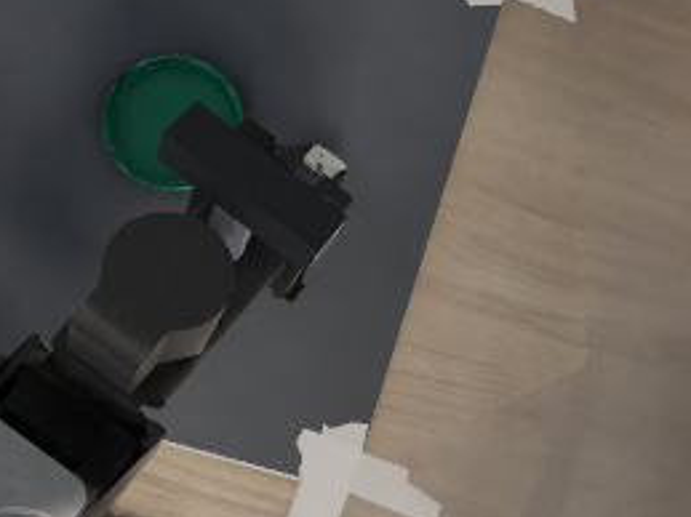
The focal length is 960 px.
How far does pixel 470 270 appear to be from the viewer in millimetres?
664

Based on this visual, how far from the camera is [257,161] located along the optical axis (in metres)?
0.458

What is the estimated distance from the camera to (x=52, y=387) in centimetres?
47.3

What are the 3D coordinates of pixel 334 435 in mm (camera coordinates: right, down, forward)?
(-5, 119, 650)

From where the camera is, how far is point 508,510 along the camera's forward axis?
2.132ft

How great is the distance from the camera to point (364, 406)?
0.653 metres

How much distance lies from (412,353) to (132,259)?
0.276m

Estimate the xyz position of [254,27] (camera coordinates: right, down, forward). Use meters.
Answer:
(-0.061, -0.160, 0.674)

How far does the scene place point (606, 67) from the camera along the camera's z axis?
0.680m

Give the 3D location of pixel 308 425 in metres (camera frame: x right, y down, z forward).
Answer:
(-0.023, 0.112, 0.651)

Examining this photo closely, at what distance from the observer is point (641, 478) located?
0.654 metres

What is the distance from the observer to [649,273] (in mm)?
667

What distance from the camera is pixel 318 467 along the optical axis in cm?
64.8
